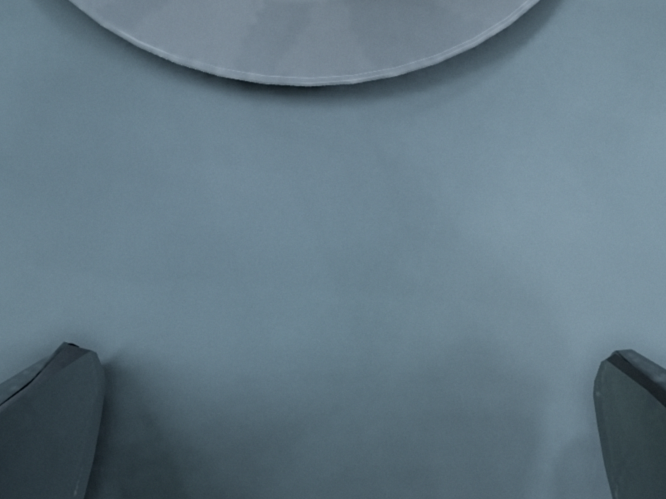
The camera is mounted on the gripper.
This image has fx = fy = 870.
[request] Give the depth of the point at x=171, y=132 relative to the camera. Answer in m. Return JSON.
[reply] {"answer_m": 0.174}
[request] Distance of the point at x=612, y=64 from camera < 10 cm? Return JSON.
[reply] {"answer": false}
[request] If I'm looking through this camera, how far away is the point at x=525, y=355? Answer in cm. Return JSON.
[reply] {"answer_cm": 16.3}
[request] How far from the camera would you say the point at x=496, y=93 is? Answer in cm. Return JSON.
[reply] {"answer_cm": 18.2}
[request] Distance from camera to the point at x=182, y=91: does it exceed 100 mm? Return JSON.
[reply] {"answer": true}
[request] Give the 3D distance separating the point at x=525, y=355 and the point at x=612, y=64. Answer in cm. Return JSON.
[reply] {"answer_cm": 6.7}
